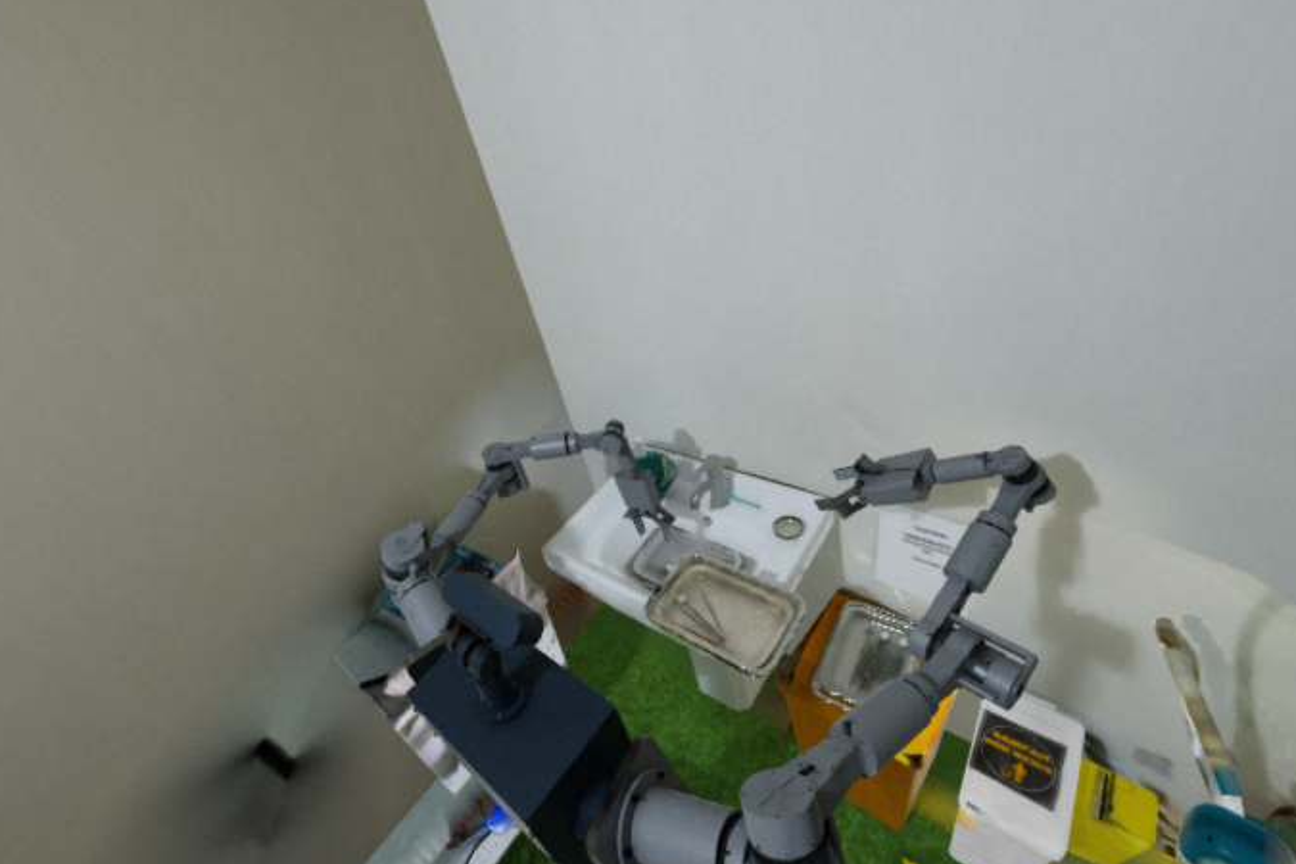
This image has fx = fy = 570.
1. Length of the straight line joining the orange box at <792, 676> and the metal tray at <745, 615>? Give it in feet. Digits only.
1.2
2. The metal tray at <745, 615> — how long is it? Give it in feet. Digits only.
0.8
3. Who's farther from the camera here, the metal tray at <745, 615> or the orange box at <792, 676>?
orange box
